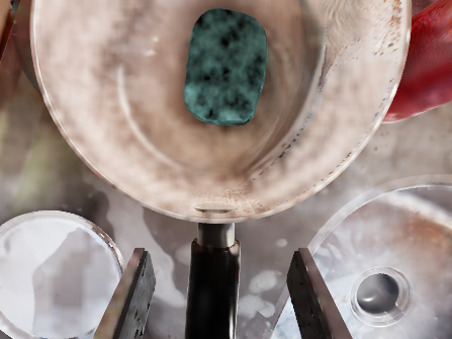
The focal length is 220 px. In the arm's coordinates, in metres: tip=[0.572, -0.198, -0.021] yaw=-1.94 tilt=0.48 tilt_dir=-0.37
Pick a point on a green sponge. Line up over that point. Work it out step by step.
Green sponge: at (230, 88)
Where the gripper would land: (221, 249)
Gap right in the picture ≈ 0.005 m
Gap up in the picture ≈ 0.100 m
Picture right, in the arm's axes = (cos(yaw), sin(yaw)) = (cos(-1.94), sin(-1.94)) = (-0.361, -0.933)
Picture up, in the arm's axes = (-sin(yaw), cos(yaw)) = (0.933, -0.361)
Move = gap right × picture right + gap up × picture up = 0.005 × (-0.361, -0.933) + 0.100 × (0.933, -0.361) = (0.091, -0.041) m
Target = tip + move = (0.572, -0.198) + (0.091, -0.041) = (0.663, -0.239) m
Length of the move = √(0.091² + (-0.041)²) = 0.100 m
Lined up already (within 0.02 m)? 0.100 ≥ 0.02, so no
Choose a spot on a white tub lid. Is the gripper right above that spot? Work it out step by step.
White tub lid: at (54, 307)
Where the gripper would land: (221, 249)
Gap right in the picture ≈ -0.146 m
Gap up in the picture ≈ -0.079 m
Picture right, in the arm's axes = (cos(yaw), sin(yaw)) = (cos(-1.94), sin(-1.94)) = (-0.361, -0.933)
Picture up, in the arm's axes = (-sin(yaw), cos(yaw)) = (0.933, -0.361)
Move = gap right × picture right + gap up × picture up = -0.146 × (-0.361, -0.933) + (-0.079) × (0.933, -0.361) = (-0.021, 0.165) m
Target = tip + move = (0.572, -0.198) + (-0.021, 0.165) = (0.551, -0.033) m
Length of the move = √((-0.021)² + 0.165²) = 0.166 m
Lined up (within 0.02 m)? 0.166 ≥ 0.02, so no
